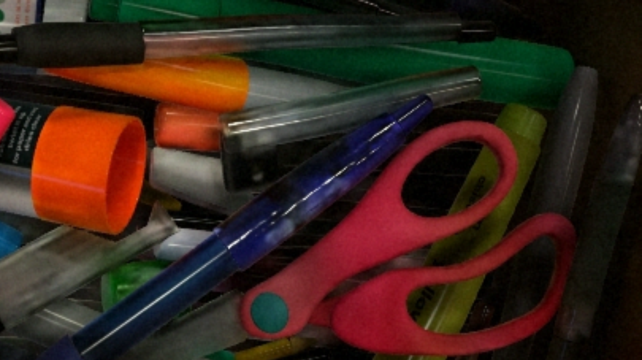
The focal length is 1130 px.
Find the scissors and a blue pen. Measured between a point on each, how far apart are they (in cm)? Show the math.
Scissors: at (346, 252), depth ≈ 25.8 cm
Blue pen: at (292, 211), depth ≈ 25.2 cm
Gap in the image plane ≈ 1.6 cm
Depth gap = 25.8 − 25.2 = 0.6 cm
Straight-line distance = √(gap in the image plane² + depth gap²) = √(1.6² + 0.6²) = 1.7 cm
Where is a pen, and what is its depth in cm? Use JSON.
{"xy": [398, 29], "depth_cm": 26.2}
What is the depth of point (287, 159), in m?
0.306
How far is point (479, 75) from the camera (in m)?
0.268
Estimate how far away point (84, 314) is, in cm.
26.5
